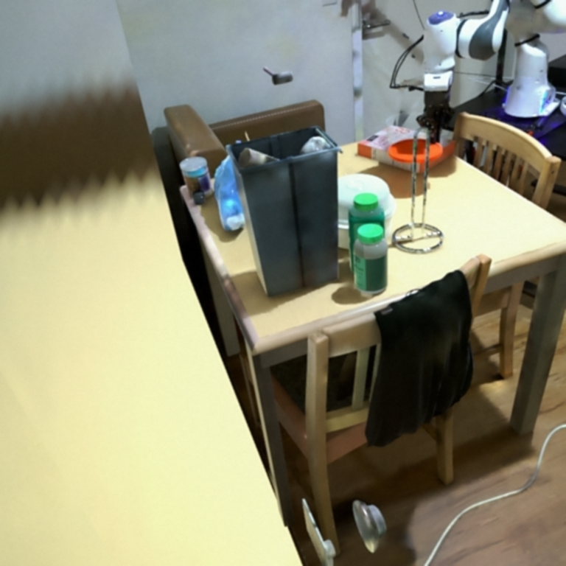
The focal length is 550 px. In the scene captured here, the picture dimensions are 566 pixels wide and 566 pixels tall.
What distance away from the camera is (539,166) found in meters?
1.615

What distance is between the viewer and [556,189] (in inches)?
116.62

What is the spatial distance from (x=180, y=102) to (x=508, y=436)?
193.9cm

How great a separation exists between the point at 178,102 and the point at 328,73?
2.417 ft

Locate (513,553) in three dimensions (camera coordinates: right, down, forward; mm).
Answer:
(653, 765, 1560)

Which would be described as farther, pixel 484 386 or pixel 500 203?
pixel 484 386

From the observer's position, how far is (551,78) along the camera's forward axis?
2.345 m

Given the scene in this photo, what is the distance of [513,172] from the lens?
1756mm

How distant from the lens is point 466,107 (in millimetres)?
2307

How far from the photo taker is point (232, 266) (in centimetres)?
148.4

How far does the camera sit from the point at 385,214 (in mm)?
1429

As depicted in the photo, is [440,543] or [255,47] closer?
[440,543]

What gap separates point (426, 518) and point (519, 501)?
0.292 meters

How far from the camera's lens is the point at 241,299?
1363 millimetres

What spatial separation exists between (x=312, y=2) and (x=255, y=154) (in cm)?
167.0

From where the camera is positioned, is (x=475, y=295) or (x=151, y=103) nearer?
(x=475, y=295)

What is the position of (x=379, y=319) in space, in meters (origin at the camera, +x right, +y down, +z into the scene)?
(0.192, 0.072, 1.088)
